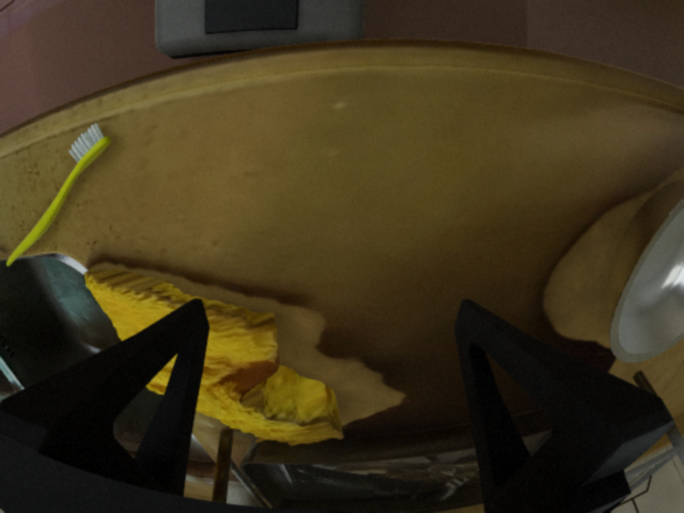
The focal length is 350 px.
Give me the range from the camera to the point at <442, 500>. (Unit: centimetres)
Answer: 42cm
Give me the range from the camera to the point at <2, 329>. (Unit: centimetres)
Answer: 37cm
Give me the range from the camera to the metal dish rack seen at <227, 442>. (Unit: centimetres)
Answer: 30cm
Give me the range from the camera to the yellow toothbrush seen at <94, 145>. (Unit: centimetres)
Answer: 15cm
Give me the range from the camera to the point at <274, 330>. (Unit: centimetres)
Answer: 22cm
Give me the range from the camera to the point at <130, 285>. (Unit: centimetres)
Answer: 21cm
